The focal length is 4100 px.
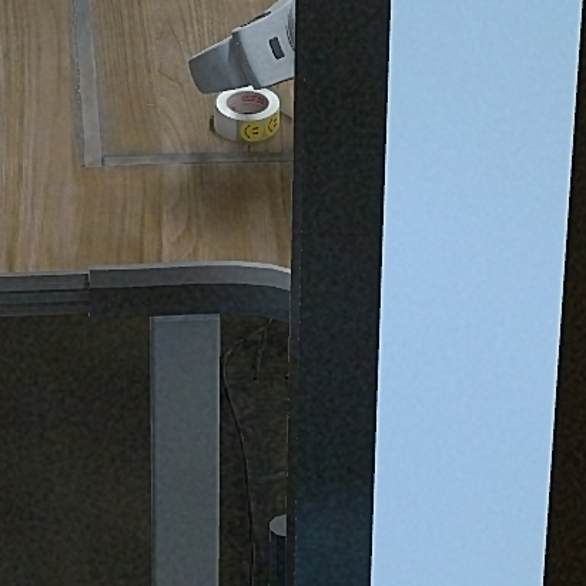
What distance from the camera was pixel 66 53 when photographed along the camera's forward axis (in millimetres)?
4336

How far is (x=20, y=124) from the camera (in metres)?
4.226

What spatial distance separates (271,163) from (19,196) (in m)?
0.261

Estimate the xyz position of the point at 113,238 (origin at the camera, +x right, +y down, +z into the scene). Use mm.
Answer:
(-178, -54, 4066)

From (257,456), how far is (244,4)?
0.926 m

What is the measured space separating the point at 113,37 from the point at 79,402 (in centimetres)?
100.1

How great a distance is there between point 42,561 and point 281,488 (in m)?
0.328

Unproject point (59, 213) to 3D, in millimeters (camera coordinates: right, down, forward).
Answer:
(-234, -80, 4100)

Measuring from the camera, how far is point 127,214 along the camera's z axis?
13.452 ft

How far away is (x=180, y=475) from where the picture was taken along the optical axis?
13.662 ft

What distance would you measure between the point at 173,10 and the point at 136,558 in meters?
0.882

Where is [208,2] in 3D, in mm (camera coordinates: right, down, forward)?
(-91, -313, 4422)

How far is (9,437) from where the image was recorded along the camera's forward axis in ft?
17.098

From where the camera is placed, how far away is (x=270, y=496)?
5.122 meters

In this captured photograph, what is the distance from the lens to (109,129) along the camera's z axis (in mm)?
4223

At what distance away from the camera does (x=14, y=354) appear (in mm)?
5352

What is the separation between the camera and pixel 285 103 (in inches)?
166.96
